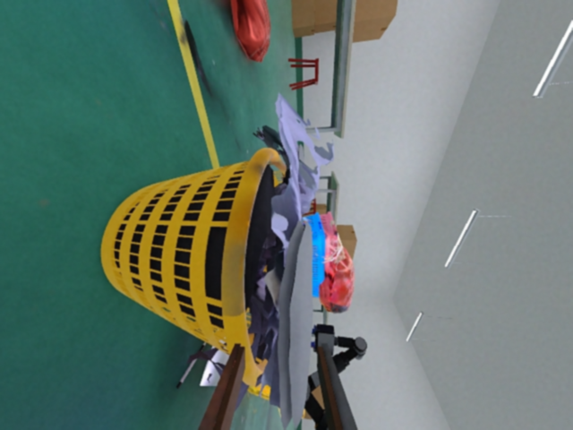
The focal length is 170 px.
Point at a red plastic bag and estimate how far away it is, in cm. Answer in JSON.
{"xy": [334, 284], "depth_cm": 91.7}
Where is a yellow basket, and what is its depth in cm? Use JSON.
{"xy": [229, 298], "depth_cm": 17.6}
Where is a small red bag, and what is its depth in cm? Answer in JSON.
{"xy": [255, 25], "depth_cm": 78.0}
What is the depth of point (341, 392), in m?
0.080
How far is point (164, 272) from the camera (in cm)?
23.1
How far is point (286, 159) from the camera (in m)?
0.393
